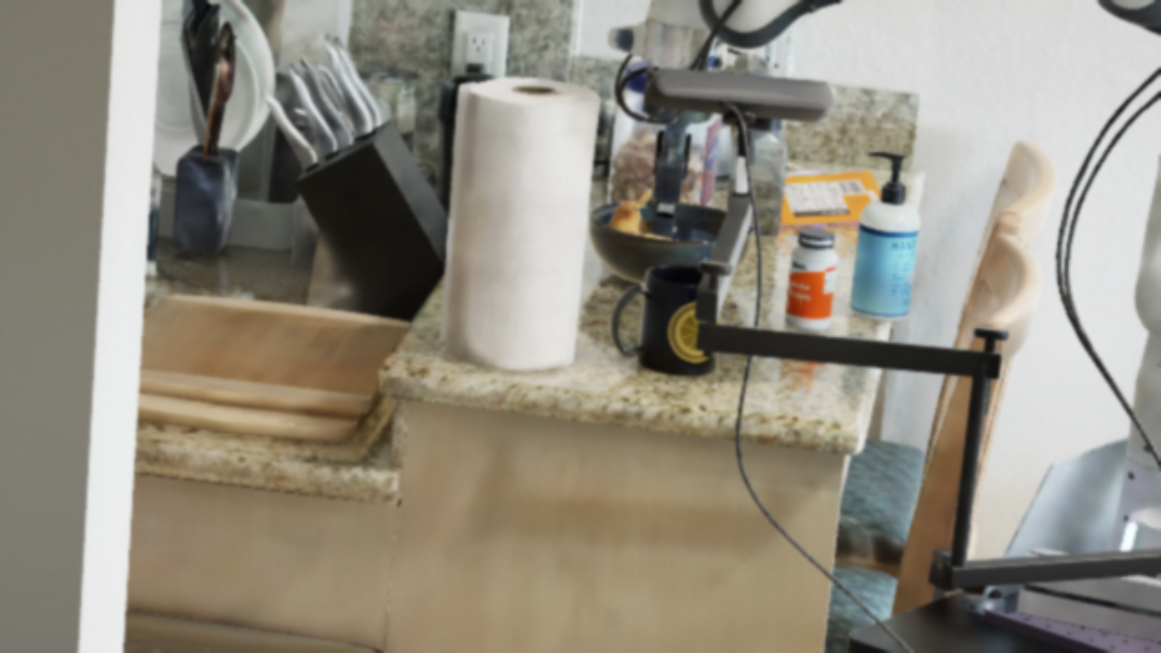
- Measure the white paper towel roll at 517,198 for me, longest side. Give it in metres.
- 0.30 m.
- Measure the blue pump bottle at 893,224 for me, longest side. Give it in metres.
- 0.13 m.
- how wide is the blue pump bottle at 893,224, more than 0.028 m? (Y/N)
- Y.
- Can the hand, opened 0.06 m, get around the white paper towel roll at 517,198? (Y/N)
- N.
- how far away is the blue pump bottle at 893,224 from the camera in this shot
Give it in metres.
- 4.21 m.
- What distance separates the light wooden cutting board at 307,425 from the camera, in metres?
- 4.01 m.
